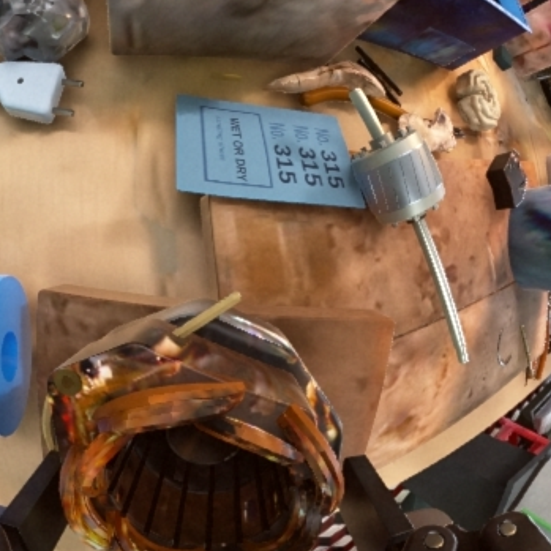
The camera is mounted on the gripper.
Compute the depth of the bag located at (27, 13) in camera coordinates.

0.103 metres

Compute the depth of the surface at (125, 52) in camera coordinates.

0.158 metres

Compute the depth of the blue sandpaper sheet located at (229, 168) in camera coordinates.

0.167 metres

